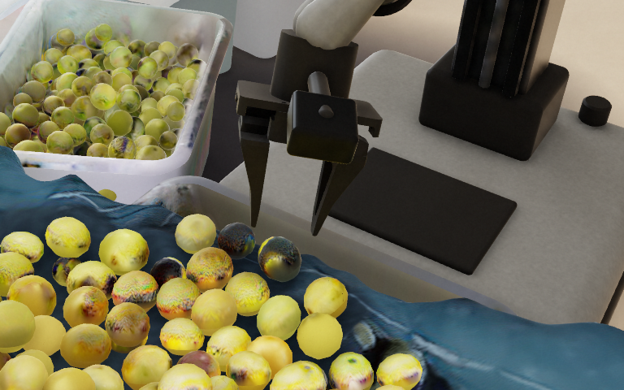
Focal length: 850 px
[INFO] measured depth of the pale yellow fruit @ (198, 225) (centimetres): 66
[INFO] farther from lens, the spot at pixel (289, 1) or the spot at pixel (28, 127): spot at pixel (289, 1)
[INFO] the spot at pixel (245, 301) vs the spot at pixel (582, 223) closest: spot at pixel (245, 301)
